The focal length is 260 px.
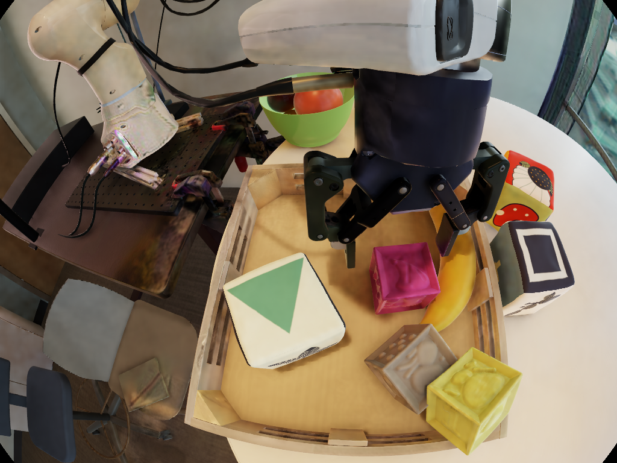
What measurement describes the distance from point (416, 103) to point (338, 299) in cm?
21.3

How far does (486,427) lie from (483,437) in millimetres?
19

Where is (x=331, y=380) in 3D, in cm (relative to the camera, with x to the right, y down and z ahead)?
(2.2, 14.3, 21.9)

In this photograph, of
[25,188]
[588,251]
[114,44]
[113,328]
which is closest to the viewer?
[588,251]

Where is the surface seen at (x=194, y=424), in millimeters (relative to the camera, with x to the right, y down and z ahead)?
(-97, 165, 162)

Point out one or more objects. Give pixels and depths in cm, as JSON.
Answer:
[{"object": "yellow block", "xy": [455, 413], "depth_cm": 12.7}, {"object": "swivel chair", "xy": [59, 383], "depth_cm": 57.6}, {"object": "grey brown block", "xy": [400, 374], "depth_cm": 16.6}, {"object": "brownish green square", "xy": [148, 386], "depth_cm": 75.4}, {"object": "white picture block", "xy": [275, 305], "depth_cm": 18.6}, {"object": "magenta block", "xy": [416, 283], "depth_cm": 21.0}]

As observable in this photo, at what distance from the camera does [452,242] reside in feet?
0.638

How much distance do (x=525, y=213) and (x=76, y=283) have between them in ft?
4.057

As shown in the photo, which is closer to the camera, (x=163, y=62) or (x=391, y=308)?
(x=163, y=62)

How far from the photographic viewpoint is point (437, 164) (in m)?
0.109

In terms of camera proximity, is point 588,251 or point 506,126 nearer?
point 588,251

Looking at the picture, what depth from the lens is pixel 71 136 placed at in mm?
647

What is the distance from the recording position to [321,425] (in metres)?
0.195

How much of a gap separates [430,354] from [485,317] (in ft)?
0.279

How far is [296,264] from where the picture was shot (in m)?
0.205

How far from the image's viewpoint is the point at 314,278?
0.198 metres

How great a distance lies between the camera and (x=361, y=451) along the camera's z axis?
0.143 m

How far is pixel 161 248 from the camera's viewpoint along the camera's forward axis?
0.377 meters
